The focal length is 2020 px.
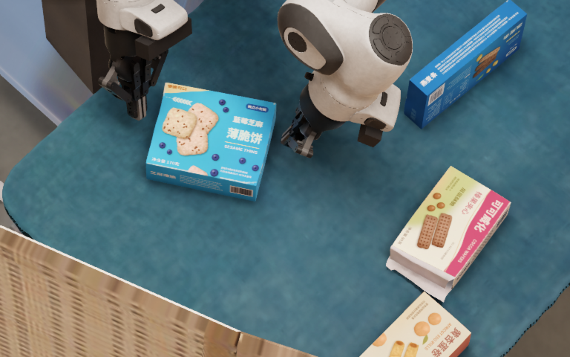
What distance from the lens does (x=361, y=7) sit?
8.839 feet

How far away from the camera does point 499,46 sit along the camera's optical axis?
9.873 feet

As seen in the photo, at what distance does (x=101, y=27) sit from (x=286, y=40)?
2.325ft

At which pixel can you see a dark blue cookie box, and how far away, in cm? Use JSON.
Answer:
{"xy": [463, 64], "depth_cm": 295.2}

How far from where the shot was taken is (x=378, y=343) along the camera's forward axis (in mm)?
2795

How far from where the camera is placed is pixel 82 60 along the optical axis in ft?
11.232

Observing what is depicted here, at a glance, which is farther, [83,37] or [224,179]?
[83,37]

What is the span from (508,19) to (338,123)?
1.178ft

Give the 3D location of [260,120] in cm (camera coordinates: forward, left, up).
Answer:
(295.2, 3.6, 8.4)

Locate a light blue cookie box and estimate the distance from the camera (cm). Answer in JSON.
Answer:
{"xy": [230, 153], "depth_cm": 292.3}

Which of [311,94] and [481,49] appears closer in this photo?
[311,94]

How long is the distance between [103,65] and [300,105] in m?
0.703

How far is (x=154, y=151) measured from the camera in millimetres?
2920

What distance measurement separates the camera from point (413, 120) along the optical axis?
118.55 inches

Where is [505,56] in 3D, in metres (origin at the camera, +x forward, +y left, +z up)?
(3.061, -0.334, 0.185)

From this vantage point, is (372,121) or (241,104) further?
(241,104)

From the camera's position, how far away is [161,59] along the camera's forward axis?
2.935 m

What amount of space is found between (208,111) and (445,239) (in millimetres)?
394

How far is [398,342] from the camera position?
279.6cm
